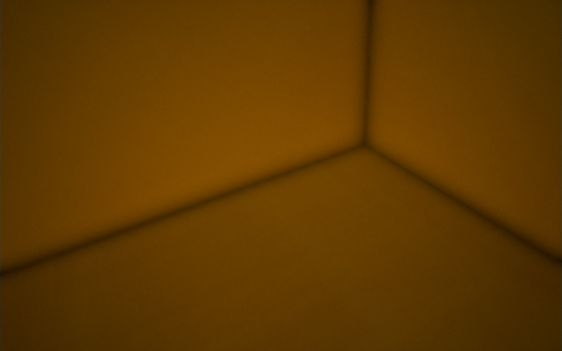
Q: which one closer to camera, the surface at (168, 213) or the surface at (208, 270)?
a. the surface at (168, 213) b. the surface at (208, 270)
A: b. the surface at (208, 270)
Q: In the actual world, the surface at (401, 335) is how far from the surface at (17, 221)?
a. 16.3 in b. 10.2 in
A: b. 10.2 in
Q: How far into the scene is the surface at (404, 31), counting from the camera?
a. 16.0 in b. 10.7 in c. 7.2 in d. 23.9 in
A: b. 10.7 in
